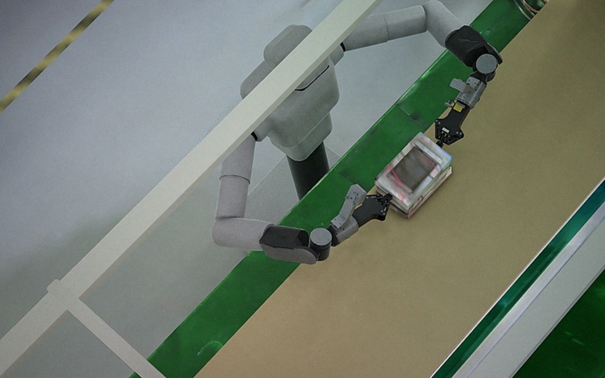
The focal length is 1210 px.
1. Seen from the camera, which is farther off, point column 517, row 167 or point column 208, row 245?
point column 208, row 245
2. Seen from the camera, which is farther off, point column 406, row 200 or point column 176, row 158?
point column 176, row 158
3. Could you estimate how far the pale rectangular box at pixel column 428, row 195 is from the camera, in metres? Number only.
3.42
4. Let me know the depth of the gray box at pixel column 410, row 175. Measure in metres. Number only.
3.36
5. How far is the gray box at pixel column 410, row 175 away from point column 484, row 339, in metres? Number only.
0.63
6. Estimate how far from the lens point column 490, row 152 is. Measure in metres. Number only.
3.48
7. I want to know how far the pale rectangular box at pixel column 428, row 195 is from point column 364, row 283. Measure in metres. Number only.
0.32
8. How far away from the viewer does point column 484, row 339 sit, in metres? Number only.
3.65
